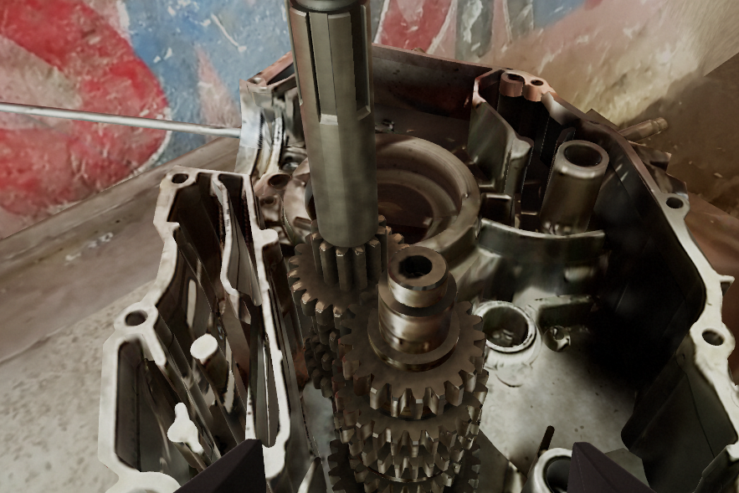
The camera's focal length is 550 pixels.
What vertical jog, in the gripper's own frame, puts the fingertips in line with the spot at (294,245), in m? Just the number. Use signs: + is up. -0.021
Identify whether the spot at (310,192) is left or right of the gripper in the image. left
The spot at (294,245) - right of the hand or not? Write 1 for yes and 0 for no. 0
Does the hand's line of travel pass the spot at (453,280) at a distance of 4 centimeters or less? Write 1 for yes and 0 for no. 1
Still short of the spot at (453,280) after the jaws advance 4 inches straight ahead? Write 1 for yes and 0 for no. 0
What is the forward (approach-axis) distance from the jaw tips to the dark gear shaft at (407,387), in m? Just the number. 0.038
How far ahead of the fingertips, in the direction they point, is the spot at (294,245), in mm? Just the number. 175
